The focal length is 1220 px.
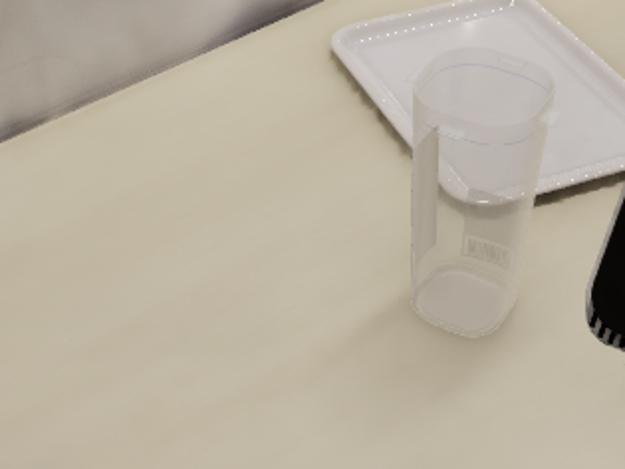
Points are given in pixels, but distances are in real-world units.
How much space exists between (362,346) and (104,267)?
7.28 inches

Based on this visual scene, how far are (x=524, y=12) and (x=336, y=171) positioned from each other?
0.892 ft

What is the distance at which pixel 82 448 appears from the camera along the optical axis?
706 mm

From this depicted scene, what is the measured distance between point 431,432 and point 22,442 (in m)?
0.235

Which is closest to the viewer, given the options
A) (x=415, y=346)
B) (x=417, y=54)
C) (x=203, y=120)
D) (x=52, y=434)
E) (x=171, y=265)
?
(x=52, y=434)

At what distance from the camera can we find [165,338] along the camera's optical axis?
0.770m

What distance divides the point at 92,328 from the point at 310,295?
5.57 inches

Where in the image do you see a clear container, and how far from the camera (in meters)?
[459,159], 0.678 meters

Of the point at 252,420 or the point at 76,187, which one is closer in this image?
the point at 252,420

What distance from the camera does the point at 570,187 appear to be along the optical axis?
88.2 centimetres

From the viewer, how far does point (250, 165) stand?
903 millimetres

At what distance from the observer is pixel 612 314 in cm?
34.2

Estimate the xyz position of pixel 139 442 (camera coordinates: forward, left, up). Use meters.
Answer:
(0.709, 0.099, -0.119)

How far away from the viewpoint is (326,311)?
0.789 meters

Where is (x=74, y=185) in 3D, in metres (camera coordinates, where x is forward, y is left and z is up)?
(0.885, 0.173, 0.035)

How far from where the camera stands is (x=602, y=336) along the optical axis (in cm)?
34.7

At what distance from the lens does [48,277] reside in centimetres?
81.3
